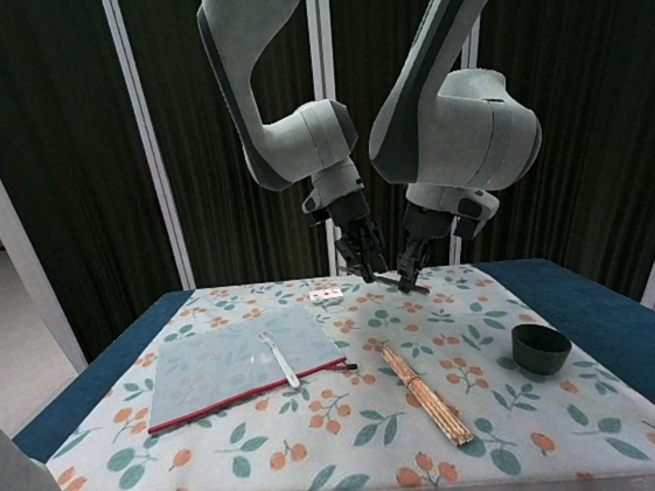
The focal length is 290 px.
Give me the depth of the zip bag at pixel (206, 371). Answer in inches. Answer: around 21 inches
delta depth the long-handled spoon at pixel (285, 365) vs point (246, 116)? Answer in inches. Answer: around 5 inches
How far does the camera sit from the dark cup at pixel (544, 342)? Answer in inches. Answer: around 20 inches
